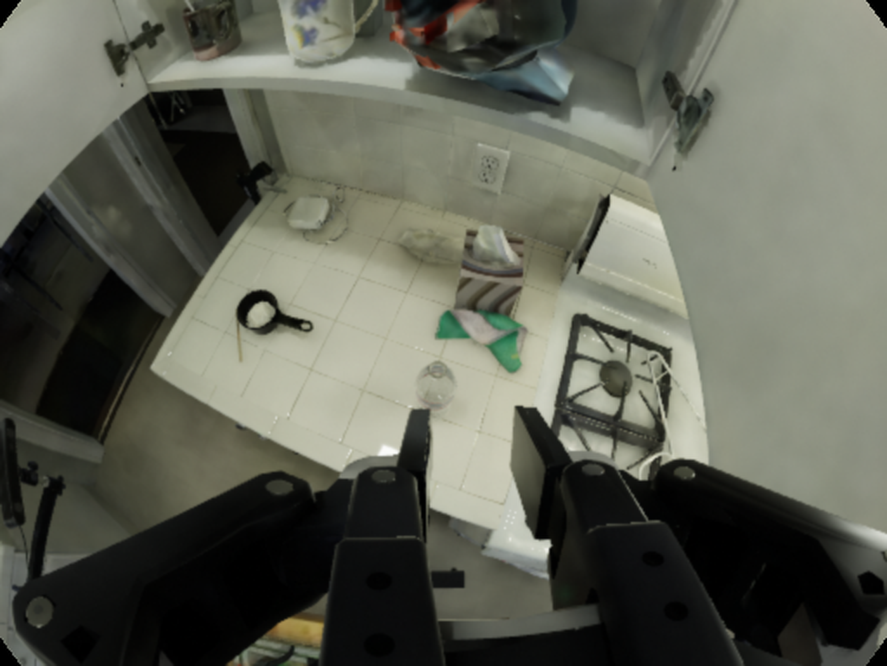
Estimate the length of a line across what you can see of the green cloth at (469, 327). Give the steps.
Real span ≈ 17.1 cm
Endpoints: (441, 314), (521, 351)
Apparent span = √((521 − 441)² + (351 − 314)²) = 88 px
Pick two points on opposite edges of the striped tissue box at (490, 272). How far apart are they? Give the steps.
Real span ≈ 11.2 cm
Endpoints: (459, 268), (523, 278)
Apparent span = √((523 − 459)² + (278 − 268)²) = 65 px
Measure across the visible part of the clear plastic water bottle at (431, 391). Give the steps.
Real span ≈ 5.6 cm
Endpoints: (415, 391), (455, 391)
Apparent span = 455 − 415 = 40 px
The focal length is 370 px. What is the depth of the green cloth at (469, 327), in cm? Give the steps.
Depth = focal length × real span / apparent span = 370 × 17.1 / 88 = 71.9 cm
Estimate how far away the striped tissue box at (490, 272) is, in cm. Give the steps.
Depth = focal length × real span / apparent span = 370 × 11.2 / 65 = 63.8 cm
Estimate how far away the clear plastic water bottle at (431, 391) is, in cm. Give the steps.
Depth = focal length × real span / apparent span = 370 × 5.6 / 40 = 51.8 cm
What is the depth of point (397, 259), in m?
0.793
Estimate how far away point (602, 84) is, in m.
0.357
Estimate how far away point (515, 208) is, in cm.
78.0
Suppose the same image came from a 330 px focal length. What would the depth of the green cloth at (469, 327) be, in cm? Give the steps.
Depth = focal length × real span / apparent span = 330 × 17.1 / 88 = 64.1 cm
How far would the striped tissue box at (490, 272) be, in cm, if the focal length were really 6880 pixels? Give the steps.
Depth = focal length × real span / apparent span = 6880 × 11.2 / 65 = 1185.5 cm
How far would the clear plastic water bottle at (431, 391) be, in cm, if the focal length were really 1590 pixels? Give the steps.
Depth = focal length × real span / apparent span = 1590 × 5.6 / 40 = 222.6 cm
